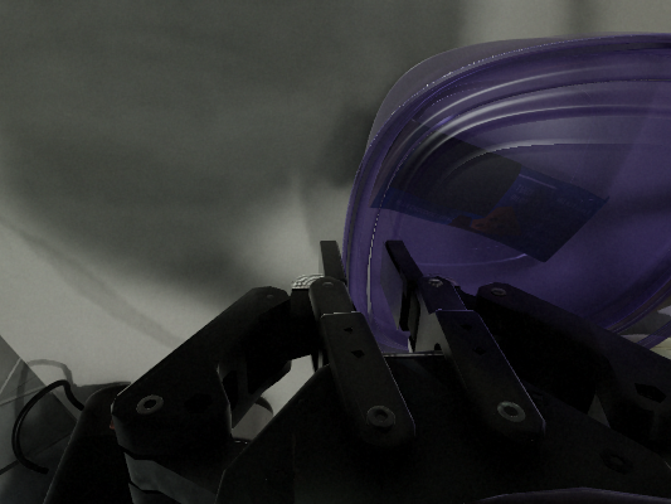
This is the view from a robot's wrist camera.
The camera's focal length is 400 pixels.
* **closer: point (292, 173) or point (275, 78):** point (275, 78)
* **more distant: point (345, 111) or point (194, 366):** point (345, 111)
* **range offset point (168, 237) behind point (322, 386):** 147 mm
